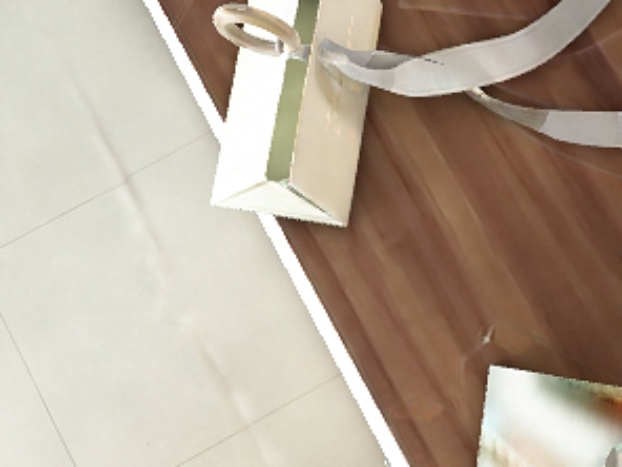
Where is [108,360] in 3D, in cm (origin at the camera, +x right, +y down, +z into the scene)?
(-42.7, 27.2, 116.9)

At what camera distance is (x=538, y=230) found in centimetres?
31.3

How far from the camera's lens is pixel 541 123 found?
1.051 feet

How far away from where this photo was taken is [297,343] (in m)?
1.175

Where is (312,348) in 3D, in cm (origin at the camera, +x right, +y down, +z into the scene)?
(0.1, 24.4, 117.4)

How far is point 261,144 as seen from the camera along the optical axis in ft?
0.852

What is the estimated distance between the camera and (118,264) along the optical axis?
47.46 inches

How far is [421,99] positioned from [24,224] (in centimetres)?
112.7

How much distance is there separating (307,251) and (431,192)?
0.075 m

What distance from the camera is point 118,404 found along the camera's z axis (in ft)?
3.781

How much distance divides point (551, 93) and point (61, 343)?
44.06 inches

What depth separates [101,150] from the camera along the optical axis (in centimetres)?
125.0

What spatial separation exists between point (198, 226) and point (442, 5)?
0.946 meters

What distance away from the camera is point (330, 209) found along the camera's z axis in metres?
0.288
